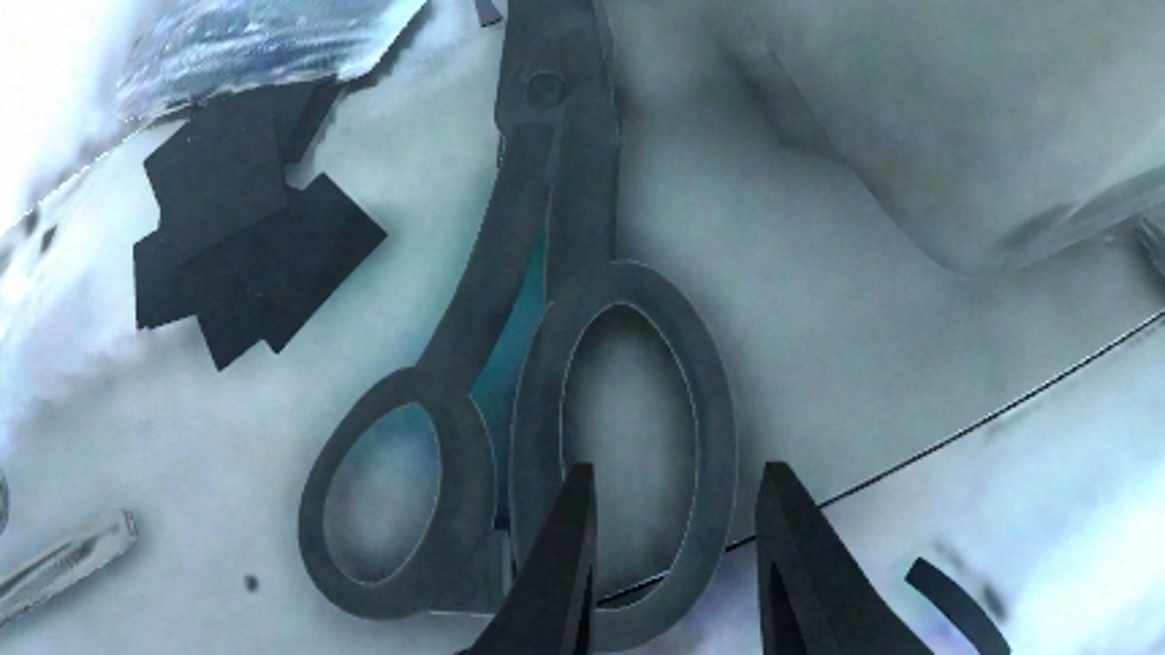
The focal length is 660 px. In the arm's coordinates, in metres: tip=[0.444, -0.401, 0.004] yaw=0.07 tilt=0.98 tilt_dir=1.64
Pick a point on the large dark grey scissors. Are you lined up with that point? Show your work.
Large dark grey scissors: at (533, 150)
Going straight down, the gripper lands at: (669, 490)
Offset right in the image ≈ -0.029 m
Offset up in the image ≈ 0.072 m
Image right, in the arm's axes = (cos(yaw), sin(yaw)) = (cos(0.07), sin(0.07)) = (0.998, 0.070)
Image up, in the arm's axes = (-sin(yaw), cos(yaw)) = (-0.070, 0.998)
Move = offset right × image right + offset up × image up = -0.029 × (0.998, 0.070) + 0.072 × (-0.070, 0.998) = (-0.034, 0.070) m
New position = tip + move = (0.444, -0.401) + (-0.034, 0.070) = (0.410, -0.331) m
Length of the move = √((-0.034)² + 0.070²) = 0.078 m
Lined up (within 0.02 m)? 0.078 ≥ 0.02, so no
